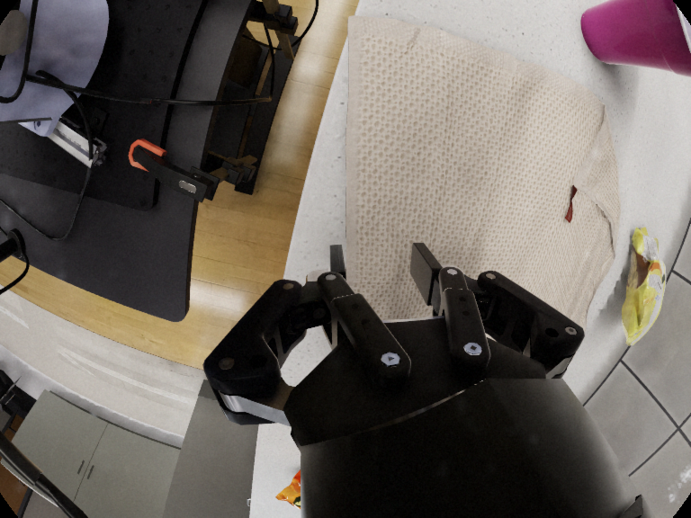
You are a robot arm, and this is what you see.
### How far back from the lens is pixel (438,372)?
about 77 millimetres

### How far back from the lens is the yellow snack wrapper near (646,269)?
about 210 millimetres

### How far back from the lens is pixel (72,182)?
about 220 millimetres

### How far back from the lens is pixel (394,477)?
about 33 millimetres

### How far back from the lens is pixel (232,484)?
about 932 millimetres

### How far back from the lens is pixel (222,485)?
about 910 millimetres

